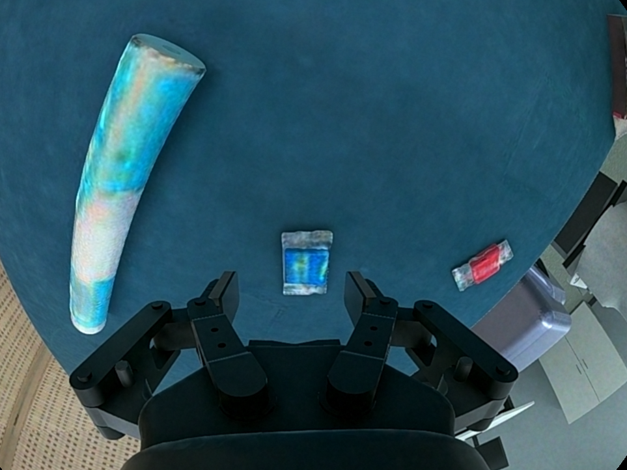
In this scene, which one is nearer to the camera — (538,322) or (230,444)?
(230,444)

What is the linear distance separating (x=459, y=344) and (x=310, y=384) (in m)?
0.05

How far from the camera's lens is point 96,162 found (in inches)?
4.39

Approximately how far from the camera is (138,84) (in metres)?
0.09

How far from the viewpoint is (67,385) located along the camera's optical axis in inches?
19.16

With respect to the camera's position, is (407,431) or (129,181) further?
(129,181)

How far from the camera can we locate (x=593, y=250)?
0.23m

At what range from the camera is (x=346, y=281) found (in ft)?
0.50

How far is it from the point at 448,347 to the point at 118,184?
180 millimetres

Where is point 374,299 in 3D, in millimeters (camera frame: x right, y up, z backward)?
(27, -28, -114)

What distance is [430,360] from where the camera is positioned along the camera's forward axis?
0.10 m

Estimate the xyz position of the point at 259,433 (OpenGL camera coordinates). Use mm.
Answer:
(-7, -25, -26)

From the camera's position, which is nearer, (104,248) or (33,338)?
(104,248)

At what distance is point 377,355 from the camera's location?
6.8 centimetres

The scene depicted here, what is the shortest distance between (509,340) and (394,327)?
475mm

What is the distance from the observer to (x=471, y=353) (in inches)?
2.81

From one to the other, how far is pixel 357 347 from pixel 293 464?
5.5 cm
